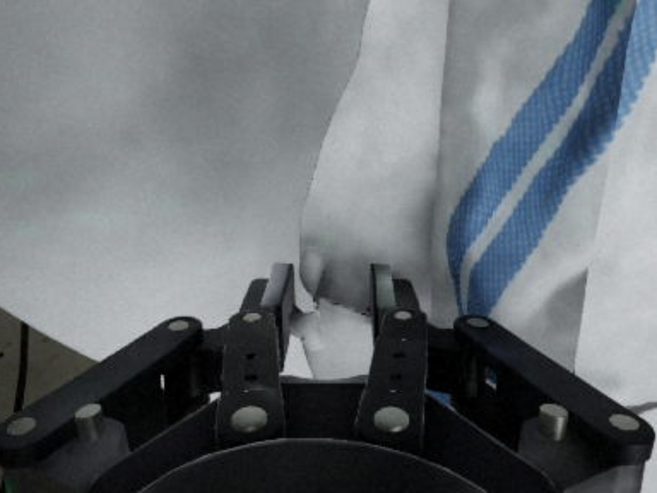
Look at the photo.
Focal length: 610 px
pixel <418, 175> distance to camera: 8 inches
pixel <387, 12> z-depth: 7 inches
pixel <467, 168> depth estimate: 7 inches
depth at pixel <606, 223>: 6 inches
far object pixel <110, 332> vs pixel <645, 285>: pixel <110, 332>
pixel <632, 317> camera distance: 7 inches
